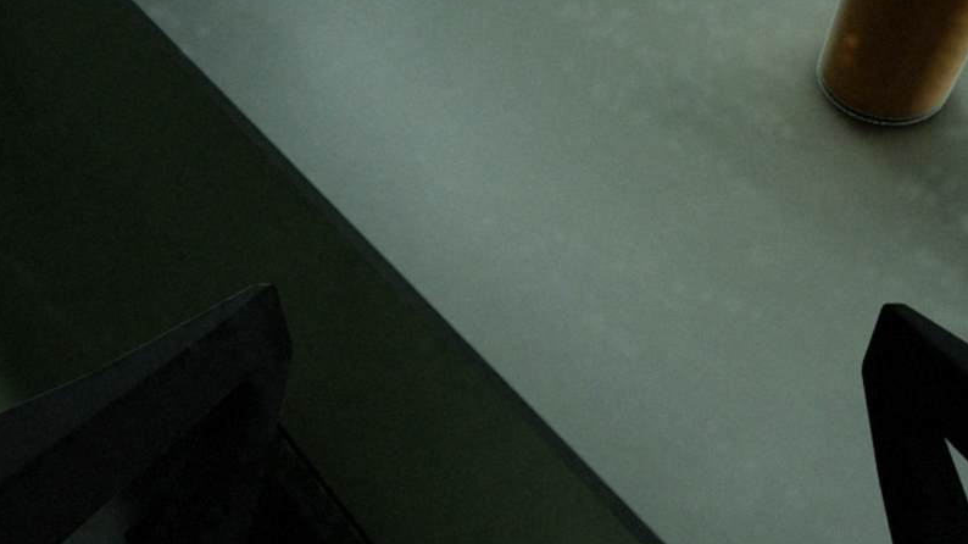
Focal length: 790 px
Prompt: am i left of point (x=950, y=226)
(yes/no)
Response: yes

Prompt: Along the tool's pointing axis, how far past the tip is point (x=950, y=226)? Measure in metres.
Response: 0.212

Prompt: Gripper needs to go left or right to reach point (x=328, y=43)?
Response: left

